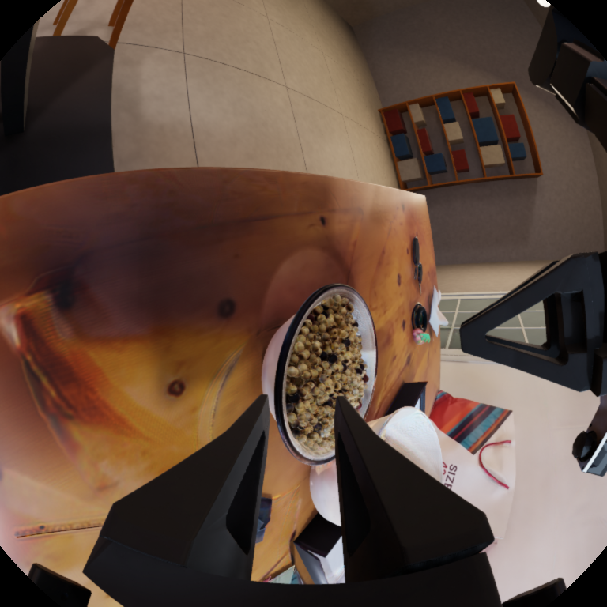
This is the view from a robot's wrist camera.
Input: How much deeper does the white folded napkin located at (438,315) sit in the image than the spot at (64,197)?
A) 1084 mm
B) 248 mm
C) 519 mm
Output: C)
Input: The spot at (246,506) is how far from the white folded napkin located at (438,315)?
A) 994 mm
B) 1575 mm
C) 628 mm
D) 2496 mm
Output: C)
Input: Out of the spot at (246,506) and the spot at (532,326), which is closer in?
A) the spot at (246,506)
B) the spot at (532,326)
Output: A)
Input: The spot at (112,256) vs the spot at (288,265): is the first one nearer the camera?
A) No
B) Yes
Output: B)
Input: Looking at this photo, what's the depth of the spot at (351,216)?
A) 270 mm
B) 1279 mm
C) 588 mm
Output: A)
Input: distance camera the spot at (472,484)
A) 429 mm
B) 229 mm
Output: A)
